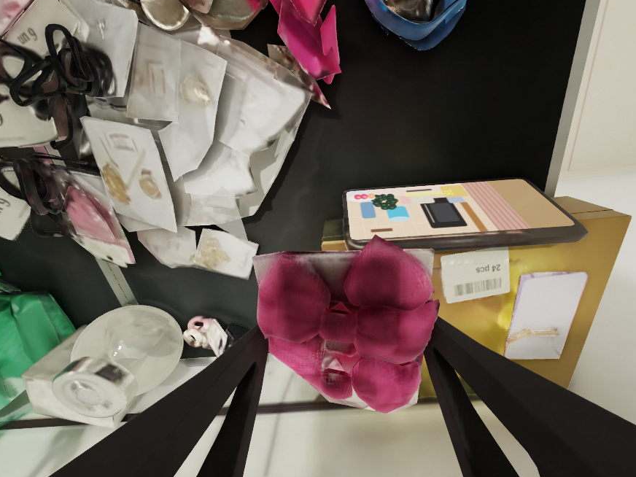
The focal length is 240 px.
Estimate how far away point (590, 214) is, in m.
0.177
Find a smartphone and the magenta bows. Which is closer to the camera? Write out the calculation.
Smartphone: pixel (478, 202), depth ≈ 18.5 cm
Magenta bows: pixel (364, 342), depth ≈ 9.4 cm
Depths: 9.4 < 18.5
Answer: magenta bows
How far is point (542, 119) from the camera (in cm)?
19.4
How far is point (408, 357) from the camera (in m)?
0.096
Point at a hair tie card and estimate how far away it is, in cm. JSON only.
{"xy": [25, 121], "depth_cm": 16.9}
